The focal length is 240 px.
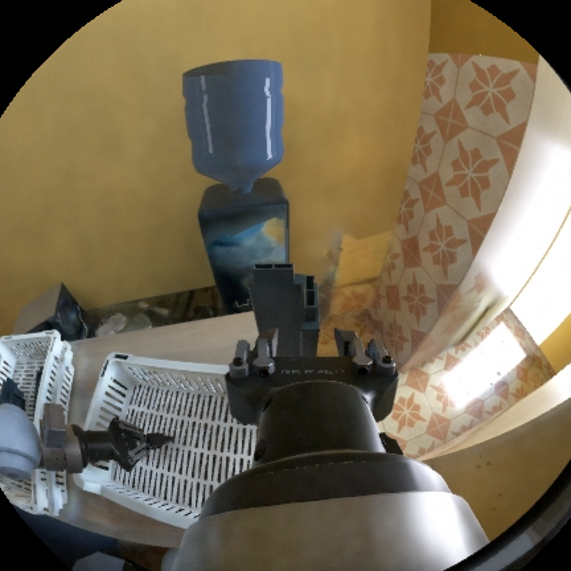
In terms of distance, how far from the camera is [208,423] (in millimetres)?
380

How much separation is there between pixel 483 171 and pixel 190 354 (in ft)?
3.17

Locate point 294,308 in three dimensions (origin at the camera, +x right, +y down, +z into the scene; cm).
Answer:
(0.9, 2.5, 26.0)

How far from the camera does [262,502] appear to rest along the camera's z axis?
29mm

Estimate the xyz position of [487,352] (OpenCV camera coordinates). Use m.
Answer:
(1.412, 0.442, 1.217)

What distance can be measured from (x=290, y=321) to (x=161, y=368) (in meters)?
0.28

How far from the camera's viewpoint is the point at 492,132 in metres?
0.42

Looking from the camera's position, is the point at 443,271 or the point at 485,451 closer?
the point at 485,451

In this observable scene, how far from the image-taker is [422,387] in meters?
1.11

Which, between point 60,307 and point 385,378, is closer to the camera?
point 385,378

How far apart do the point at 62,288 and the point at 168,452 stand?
1.06 meters

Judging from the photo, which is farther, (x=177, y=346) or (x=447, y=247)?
(x=447, y=247)

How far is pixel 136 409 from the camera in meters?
0.39

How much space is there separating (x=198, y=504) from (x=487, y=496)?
0.75m

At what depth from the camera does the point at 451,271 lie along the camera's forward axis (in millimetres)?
744

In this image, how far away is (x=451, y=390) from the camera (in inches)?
42.08

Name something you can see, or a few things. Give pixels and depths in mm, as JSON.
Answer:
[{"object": "water bottle", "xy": [225, 124], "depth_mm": 458}, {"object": "white basket", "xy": [93, 476], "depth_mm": 238}]

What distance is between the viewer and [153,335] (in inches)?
21.11
